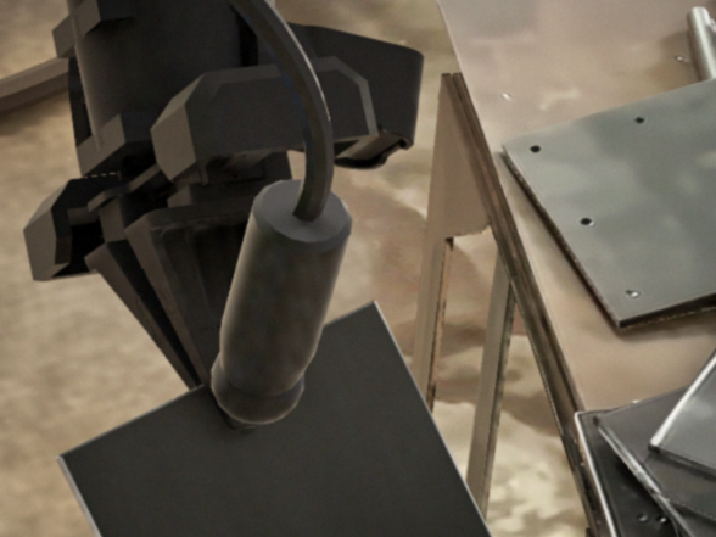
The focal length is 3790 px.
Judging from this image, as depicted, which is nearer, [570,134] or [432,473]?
[432,473]

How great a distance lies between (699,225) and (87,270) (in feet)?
1.176

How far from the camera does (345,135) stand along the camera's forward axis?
1170mm

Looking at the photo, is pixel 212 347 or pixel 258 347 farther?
pixel 212 347

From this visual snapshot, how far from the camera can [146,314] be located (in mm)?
1243

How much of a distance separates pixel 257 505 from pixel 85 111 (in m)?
0.305

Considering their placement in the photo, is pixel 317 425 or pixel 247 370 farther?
pixel 317 425

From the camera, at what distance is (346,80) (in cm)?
117.4

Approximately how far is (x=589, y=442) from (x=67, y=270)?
0.879 feet

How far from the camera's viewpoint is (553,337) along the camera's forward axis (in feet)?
5.111

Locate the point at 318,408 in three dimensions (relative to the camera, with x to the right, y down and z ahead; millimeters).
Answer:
(-13, 46, 1246)

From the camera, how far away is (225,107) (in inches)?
45.57

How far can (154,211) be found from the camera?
3.946 feet

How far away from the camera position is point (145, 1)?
1229 mm

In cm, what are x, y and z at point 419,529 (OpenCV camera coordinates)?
(2.0, 8.6, 125.1)

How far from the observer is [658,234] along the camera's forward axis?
1588mm

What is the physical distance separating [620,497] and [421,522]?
0.234 metres
